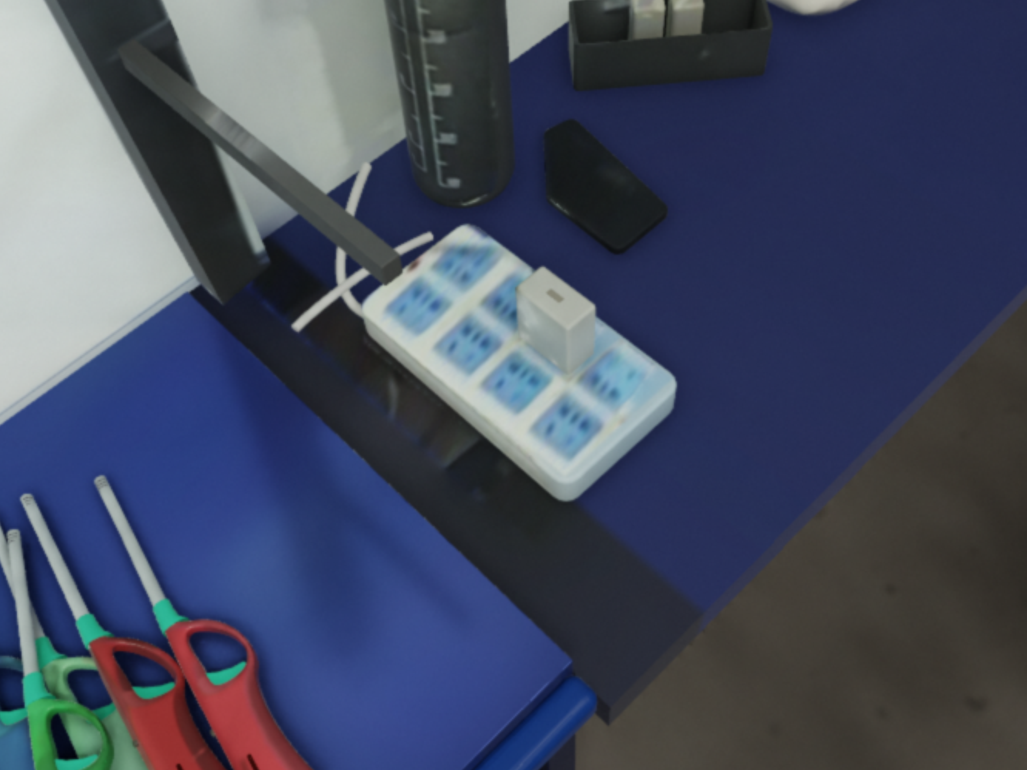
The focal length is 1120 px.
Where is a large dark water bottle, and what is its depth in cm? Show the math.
Location: (463, 133)
Endpoints: (396, 74), (510, 68)
Apparent span = sqrt((510 - 396)^2 + (74 - 68)^2) = 114 px
True span ≈ 8.2 cm
Distance from the camera = focal length * true span / apparent span = 1120 * 8.2 / 114 = 80.6 cm
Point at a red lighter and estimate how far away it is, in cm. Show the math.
Location: (188, 763)
Endpoints: (100, 674), (155, 645)
Apparent span = sqrt((155 - 100)^2 + (674 - 645)^2) = 62 px
True span ≈ 3.6 cm
Distance from the camera = focal length * true span / apparent span = 1120 * 3.6 / 62 = 65.0 cm
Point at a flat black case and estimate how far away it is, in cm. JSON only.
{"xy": [617, 212], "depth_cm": 87.1}
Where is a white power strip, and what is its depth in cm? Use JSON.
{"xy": [460, 329], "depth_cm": 79.7}
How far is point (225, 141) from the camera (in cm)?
59.5
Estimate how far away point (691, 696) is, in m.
1.41
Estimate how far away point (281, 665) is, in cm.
68.0
